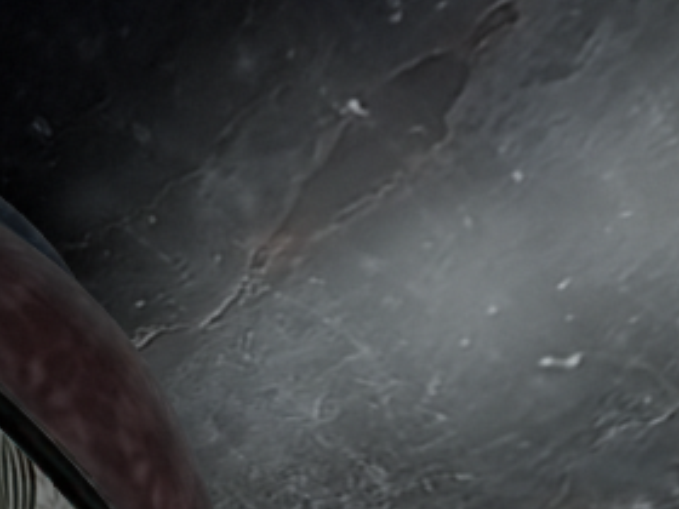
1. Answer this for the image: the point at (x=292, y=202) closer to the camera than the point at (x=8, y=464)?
No.
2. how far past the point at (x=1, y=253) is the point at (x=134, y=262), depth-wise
4.4 inches.
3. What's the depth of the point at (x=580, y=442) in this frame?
8.1 inches.
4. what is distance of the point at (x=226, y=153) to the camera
7.3 inches.
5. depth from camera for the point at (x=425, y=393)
8.1 inches.
